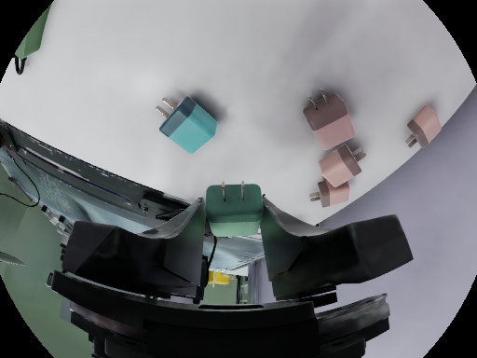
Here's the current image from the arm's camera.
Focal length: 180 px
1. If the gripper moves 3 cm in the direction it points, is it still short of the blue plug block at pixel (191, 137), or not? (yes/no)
Yes
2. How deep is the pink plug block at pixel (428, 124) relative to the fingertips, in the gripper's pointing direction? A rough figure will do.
4 cm
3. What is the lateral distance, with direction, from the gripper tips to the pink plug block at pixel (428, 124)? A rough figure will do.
Right: 23 cm
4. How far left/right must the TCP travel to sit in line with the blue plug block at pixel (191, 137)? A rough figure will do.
Left: 4 cm
